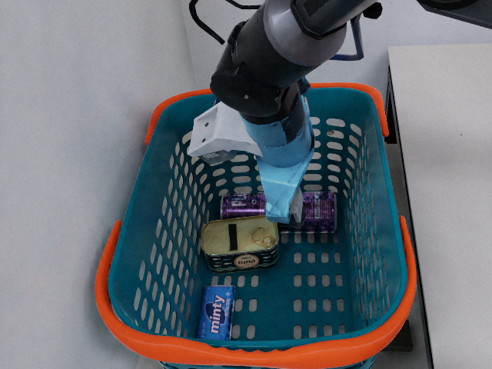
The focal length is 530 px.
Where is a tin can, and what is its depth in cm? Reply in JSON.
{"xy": [237, 239], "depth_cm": 67.9}
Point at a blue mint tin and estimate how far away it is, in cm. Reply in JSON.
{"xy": [218, 296], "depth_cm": 65.6}
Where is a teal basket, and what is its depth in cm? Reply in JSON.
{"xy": [147, 208], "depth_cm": 55.1}
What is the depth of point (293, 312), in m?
0.65
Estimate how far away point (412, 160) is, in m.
0.61
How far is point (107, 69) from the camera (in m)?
0.53
